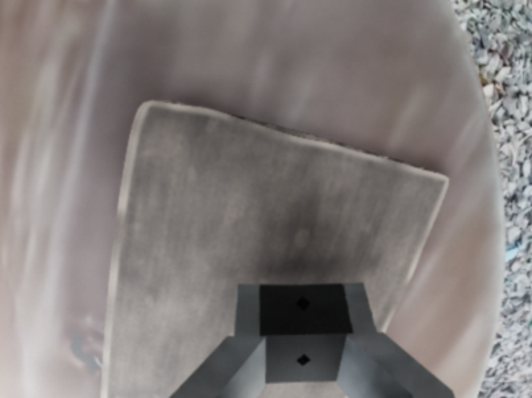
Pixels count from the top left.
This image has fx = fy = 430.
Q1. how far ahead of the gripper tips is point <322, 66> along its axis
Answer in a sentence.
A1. Looking down the gripper's axis, the fingertips are behind point <322, 66> by 0.018 metres.

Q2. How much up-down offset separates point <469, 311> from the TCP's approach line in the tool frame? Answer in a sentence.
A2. The TCP, moving up or down in the tool frame to center on point <469, 311>, needs to go 0.018 metres down.

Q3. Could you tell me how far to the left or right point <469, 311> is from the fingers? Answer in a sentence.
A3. The side-to-side move that centers the gripper on point <469, 311> is 0.055 metres right.

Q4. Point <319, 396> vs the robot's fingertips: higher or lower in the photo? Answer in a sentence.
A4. In the photo, point <319, 396> appears lower than the robot's fingertips.

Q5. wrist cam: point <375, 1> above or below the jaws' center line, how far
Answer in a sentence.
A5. In the wrist camera image, the vertical offset of point <375, 1> from the gripper's pointing line is 0.066 metres up.

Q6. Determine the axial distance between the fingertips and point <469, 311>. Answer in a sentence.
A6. To be level with point <469, 311>, the gripper must still advance 0.007 metres.

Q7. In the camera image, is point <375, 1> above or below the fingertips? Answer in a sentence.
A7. In the camera image, point <375, 1> is above the fingertips.

